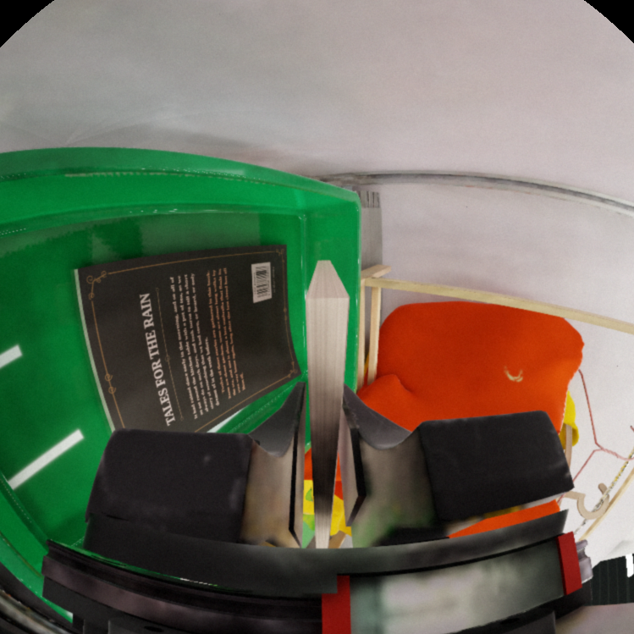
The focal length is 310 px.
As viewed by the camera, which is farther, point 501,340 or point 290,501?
point 501,340

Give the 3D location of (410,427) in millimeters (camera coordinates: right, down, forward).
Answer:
(147, 170, 438)

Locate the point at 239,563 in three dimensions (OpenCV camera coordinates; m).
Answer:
(-0.007, 0.022, 0.021)

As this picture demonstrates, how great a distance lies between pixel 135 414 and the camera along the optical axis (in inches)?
6.81

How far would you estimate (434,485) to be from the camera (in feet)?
0.090

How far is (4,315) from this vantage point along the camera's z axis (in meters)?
0.102

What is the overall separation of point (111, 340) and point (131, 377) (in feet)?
0.096

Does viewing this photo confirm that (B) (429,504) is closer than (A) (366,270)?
Yes

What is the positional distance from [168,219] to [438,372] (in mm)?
443

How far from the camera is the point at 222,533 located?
0.89 inches

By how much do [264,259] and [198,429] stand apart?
0.538ft

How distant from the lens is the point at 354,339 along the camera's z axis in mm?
353

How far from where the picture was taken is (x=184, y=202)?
0.199 meters

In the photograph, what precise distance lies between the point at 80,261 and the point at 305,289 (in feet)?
0.847

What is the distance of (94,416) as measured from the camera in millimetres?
155

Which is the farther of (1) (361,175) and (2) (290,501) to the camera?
(1) (361,175)

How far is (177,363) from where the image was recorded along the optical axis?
0.676 feet
